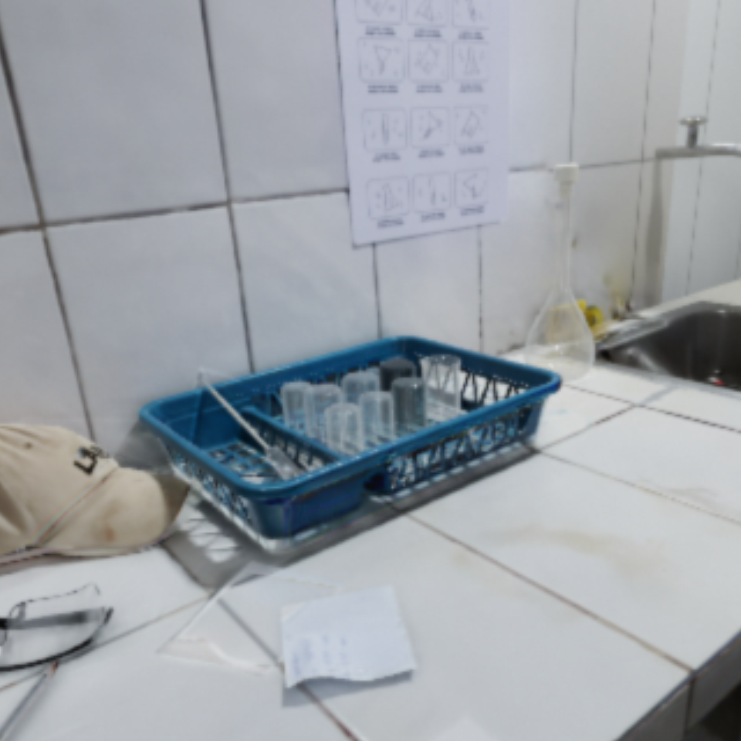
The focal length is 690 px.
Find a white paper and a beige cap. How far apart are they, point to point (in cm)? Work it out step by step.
White paper: pixel (329, 640), depth ≈ 50.2 cm
Beige cap: pixel (1, 480), depth ≈ 60.7 cm
Offset across the image ≈ 31.7 cm
Depth offset = 60.7 - 50.2 = 10.5 cm
Distance = √(offset across the image² + depth offset²) = √(31.7² + 10.5²) = 33.4 cm
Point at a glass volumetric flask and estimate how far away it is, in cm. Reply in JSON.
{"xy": [563, 355], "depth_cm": 97.1}
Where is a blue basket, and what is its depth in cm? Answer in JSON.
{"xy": [202, 417], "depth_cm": 81.8}
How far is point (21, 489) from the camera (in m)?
0.610
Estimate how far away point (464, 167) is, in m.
0.985
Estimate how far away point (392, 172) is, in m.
0.912
